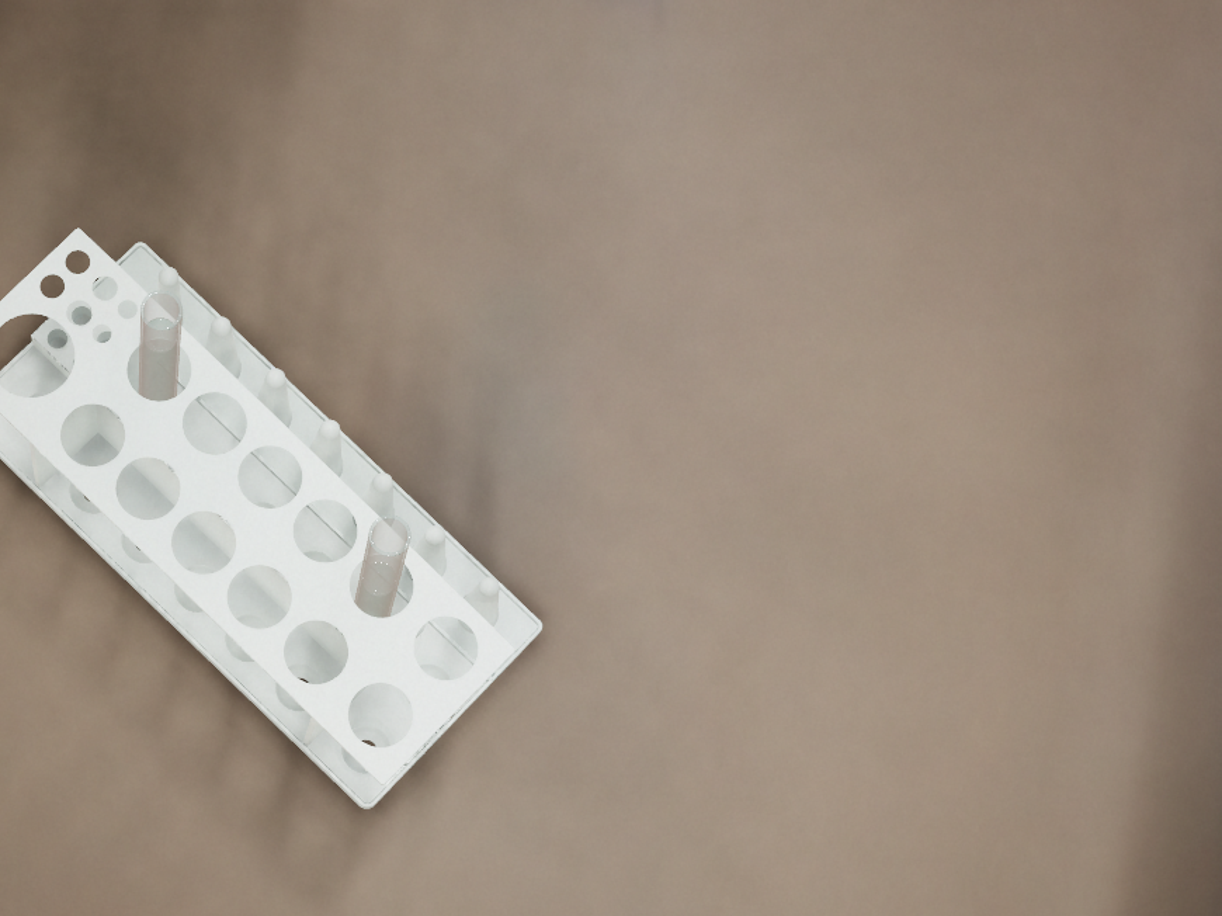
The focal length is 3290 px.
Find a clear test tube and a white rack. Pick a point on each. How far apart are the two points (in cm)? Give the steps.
Clear test tube: at (156, 311), depth ≈ 117.2 cm
White rack: at (215, 520), depth ≈ 124.2 cm
Offset in the image plane ≈ 7.6 cm
Depth offset = 124.2 - 117.2 = 7.0 cm
Straight-line distance = √(offset in the image plane² + depth offset²) = √(7.6² + 7.0²) = 10.3 cm
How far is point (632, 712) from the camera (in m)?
1.296
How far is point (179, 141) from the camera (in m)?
1.321
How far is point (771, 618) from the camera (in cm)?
130.9
